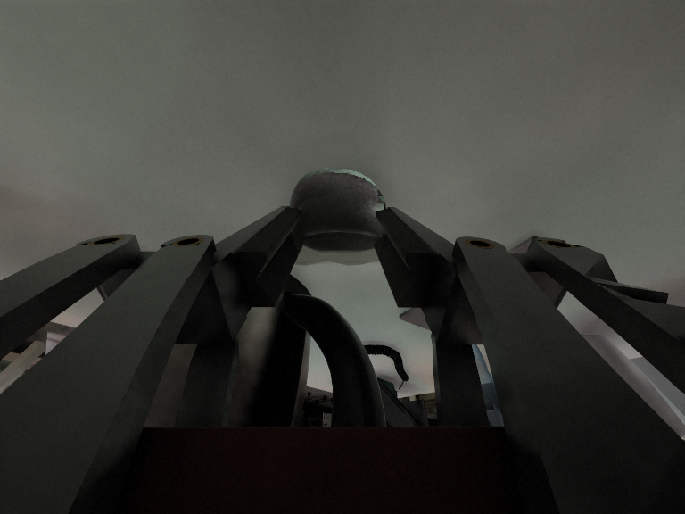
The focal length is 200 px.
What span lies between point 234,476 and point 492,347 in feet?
0.089

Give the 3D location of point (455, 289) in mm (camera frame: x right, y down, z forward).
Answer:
(26, 8, 47)

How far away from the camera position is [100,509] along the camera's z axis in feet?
0.040

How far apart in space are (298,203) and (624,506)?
0.374ft

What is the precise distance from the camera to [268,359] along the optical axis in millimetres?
125

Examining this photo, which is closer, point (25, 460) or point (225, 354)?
point (25, 460)

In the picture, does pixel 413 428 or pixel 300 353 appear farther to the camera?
pixel 300 353

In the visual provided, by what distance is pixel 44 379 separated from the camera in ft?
0.055

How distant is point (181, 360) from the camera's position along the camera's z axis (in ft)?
0.334

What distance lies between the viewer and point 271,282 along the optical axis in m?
0.067

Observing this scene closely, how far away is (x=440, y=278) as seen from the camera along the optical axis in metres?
0.053

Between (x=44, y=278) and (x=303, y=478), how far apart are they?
47mm

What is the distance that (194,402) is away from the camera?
4.0 cm

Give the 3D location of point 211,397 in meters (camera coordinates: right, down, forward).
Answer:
(-0.027, 0.029, 0.041)

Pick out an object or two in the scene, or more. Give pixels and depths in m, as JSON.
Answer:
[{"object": "black coiled phone cord", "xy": [383, 351], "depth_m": 0.285}]

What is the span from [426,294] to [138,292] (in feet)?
0.207

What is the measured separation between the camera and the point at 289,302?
14.7 cm

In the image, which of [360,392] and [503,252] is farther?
[360,392]
